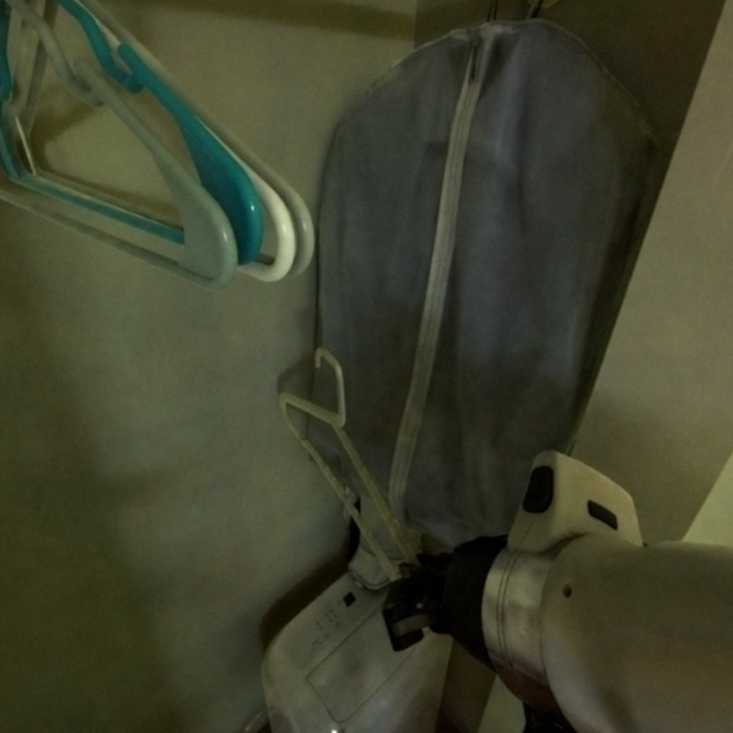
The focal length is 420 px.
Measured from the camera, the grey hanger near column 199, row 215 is 6.0 inches away.
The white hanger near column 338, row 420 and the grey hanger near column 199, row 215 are 14.0 inches apart.
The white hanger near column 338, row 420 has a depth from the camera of 19.2 inches.
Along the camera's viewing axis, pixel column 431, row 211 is 20.9 inches out.
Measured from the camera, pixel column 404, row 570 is 15.9 inches away.
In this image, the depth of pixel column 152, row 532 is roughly 29.4 inches.
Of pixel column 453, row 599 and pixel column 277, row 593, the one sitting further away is pixel column 277, row 593.
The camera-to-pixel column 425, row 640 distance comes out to 38.8 inches.
